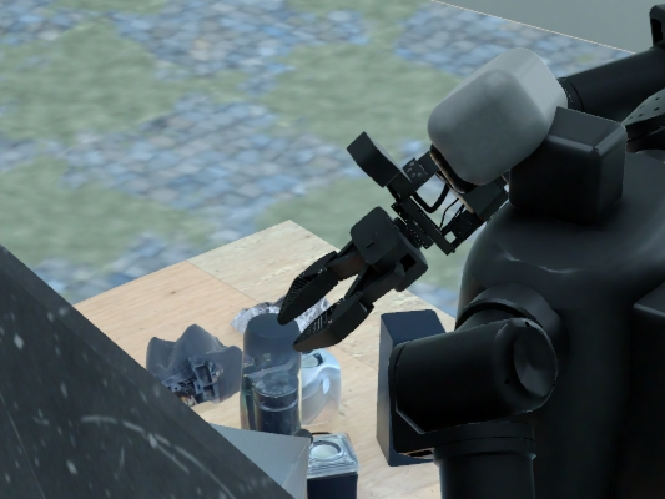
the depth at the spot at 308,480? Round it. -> 13 ft
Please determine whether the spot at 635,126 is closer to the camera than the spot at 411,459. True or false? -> true
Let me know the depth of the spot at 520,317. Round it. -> 10 ft
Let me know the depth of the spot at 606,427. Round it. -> 10 ft
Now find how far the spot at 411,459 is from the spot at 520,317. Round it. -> 3 ft
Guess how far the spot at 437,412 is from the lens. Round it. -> 10 ft
